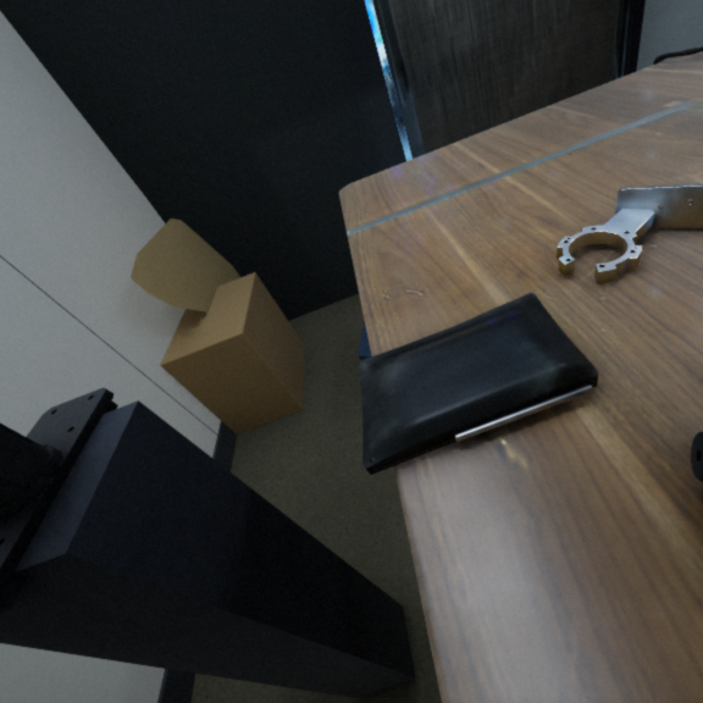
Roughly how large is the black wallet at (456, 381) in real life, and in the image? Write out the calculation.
Physical size ~ 13.8 cm
Edge pixels: (362, 417), (569, 339)
Size in the image = sqrt((569 - 362)**2 + (417 - 339)**2) = 221 px
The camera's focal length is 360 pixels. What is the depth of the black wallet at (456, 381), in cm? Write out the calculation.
Distance from the camera = focal length * physical size / size in the image = 360 * 13.8 / 221 = 22.5 cm
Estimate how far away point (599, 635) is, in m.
0.135
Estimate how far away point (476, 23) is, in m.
1.438
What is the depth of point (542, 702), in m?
0.127
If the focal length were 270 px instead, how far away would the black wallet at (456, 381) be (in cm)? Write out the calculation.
Distance from the camera = focal length * physical size / size in the image = 270 * 13.8 / 221 = 16.9 cm
